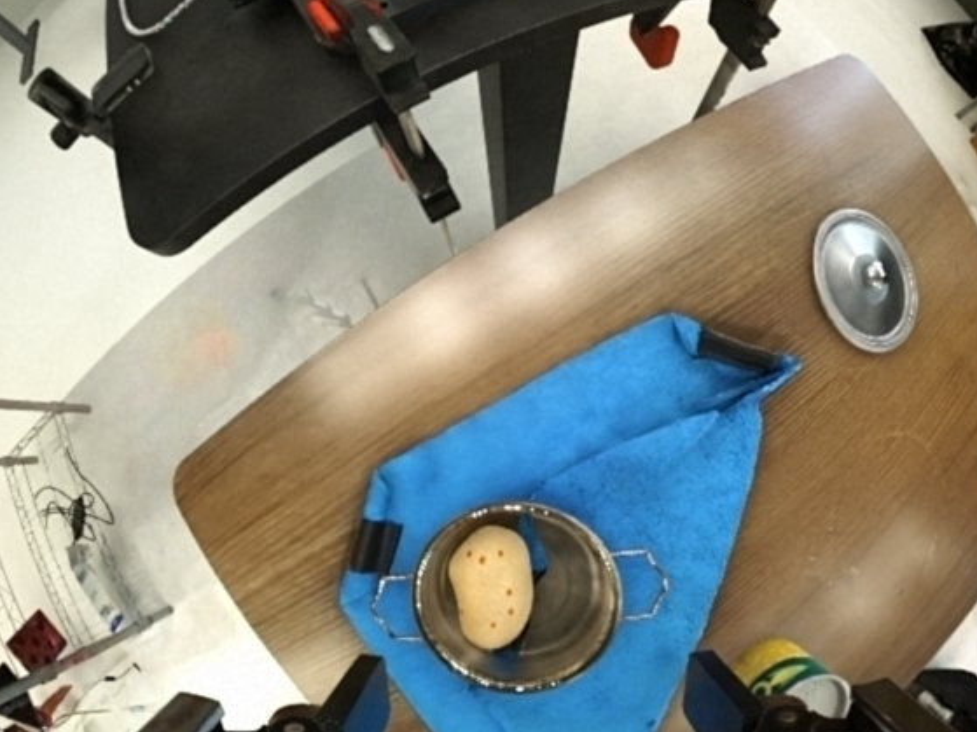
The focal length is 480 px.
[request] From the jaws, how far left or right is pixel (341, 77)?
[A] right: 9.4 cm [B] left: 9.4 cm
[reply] B
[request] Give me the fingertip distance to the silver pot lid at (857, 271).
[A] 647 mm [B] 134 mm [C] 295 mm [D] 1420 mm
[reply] C
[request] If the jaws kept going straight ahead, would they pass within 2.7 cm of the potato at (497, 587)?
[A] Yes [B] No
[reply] A
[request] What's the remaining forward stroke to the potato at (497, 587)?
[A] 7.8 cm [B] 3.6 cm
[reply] A
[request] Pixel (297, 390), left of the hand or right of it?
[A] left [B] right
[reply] A
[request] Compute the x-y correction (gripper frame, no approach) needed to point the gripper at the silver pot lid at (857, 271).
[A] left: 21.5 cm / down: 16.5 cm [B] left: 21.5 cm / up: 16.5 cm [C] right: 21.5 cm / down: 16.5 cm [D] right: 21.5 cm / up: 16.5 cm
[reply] D
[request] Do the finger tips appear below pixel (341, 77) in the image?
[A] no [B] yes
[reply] B
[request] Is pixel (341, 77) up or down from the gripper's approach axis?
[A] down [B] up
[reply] B
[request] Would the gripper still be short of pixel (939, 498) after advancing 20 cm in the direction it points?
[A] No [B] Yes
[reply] A
